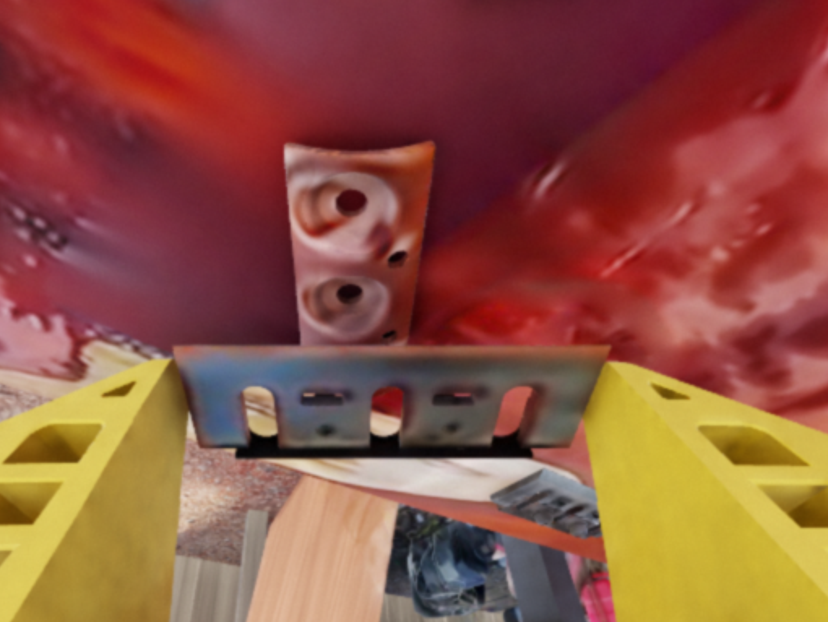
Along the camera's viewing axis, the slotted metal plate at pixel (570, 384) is 0.095m out.
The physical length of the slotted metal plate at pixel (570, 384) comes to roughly 0.081m.
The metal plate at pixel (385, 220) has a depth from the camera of 0.105m.
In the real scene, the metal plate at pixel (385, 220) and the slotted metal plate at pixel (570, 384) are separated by 0.050m, point to point.
